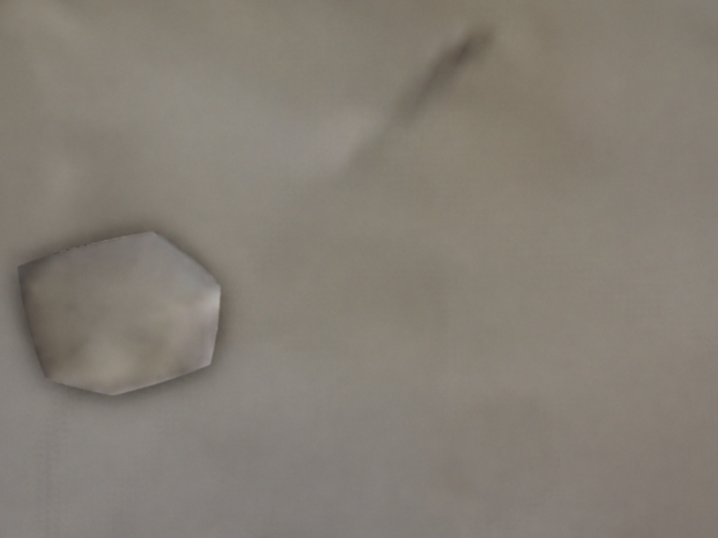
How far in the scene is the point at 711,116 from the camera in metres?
0.197

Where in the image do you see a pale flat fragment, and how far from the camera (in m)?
(150,305), 0.195 m

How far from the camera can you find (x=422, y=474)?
202mm

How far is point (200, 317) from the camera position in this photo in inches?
7.74

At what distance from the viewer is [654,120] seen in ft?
0.646

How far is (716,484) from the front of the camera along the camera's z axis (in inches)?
7.96

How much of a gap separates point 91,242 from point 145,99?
2.9cm

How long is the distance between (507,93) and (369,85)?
26mm

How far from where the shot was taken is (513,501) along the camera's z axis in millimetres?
203

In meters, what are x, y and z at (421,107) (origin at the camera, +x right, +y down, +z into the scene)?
(0.012, -0.031, 0.197)

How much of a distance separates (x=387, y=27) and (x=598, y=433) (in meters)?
0.089

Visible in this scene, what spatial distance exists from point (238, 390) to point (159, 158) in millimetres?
47

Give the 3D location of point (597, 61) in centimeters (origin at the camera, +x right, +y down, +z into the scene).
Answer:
(4.6, -4.0, 19.6)

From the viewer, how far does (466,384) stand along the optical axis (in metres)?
0.201

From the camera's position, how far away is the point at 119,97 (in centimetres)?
19.8
